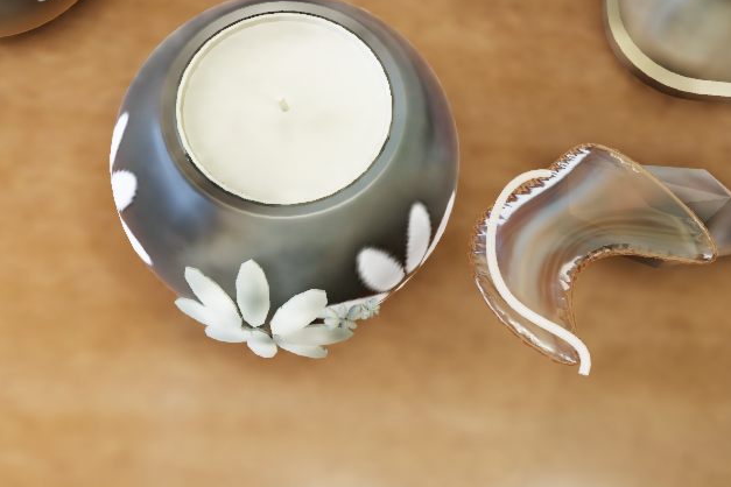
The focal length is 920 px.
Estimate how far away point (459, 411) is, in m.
0.192
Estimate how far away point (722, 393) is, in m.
0.199
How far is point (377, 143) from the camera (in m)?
0.155
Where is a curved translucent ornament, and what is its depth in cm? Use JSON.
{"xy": [610, 199], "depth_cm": 18.6}
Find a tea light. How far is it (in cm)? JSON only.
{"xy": [309, 124], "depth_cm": 15.6}
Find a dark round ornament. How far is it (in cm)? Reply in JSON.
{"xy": [206, 234], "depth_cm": 14.9}
